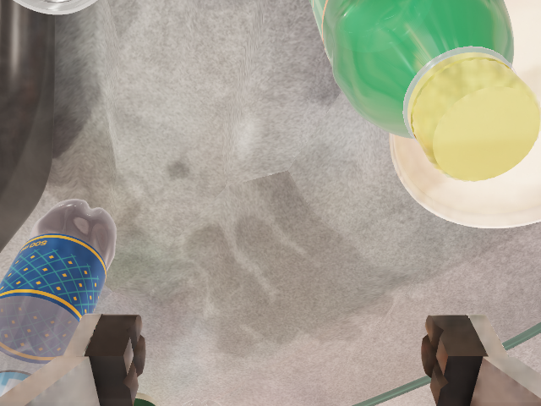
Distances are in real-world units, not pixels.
point-to-point distance the spot at <100, 345>–the spot at <438, 84> = 4.3 in
excess range of the spot at <56, 287> relative to the spot at <438, 84> = 7.7 in
depth to the spot at <46, 263> = 13.6 in
nearer the camera, the spot at <71, 238> or the spot at <100, 345> = the spot at <100, 345>
